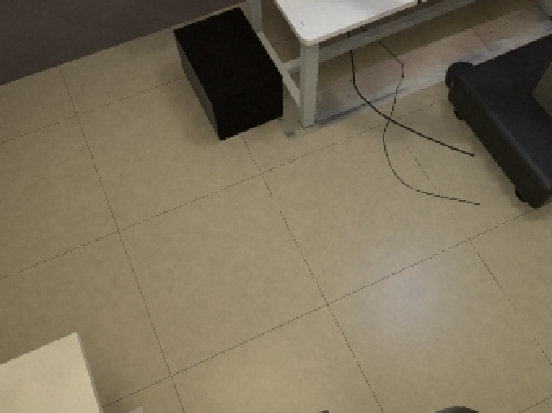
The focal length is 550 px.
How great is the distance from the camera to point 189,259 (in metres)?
2.09

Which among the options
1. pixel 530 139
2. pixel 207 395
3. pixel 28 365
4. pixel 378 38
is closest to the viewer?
pixel 28 365

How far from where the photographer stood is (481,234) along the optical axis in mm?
2099

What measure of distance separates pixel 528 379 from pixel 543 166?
76.2 cm

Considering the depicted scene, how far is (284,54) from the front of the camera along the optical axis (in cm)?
252.3

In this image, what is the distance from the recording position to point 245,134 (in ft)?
7.66

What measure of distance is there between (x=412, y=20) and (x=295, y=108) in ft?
2.30

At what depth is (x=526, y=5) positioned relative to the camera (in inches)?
103.08

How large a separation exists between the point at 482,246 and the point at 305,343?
0.78 meters

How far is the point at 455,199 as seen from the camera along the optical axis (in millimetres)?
2165

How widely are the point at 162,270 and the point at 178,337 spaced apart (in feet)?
0.87

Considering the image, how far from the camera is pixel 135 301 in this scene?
2020mm

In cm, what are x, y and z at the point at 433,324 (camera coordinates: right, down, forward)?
(56.6, 42.3, 195.0)

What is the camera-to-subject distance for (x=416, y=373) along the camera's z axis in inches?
73.90

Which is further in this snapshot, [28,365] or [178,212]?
[178,212]

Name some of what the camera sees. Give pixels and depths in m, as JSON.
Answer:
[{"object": "black box", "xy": [219, 49], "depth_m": 2.206}]

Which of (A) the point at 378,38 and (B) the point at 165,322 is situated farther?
(A) the point at 378,38

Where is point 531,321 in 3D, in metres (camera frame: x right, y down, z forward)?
(0.916, 0.411, 1.945)
